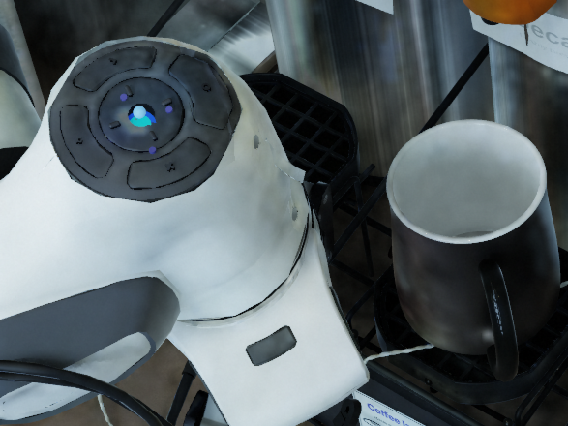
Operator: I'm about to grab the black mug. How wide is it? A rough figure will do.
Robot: 9 cm
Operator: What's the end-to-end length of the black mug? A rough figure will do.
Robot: 12 cm
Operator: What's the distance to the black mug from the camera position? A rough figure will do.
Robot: 120 cm
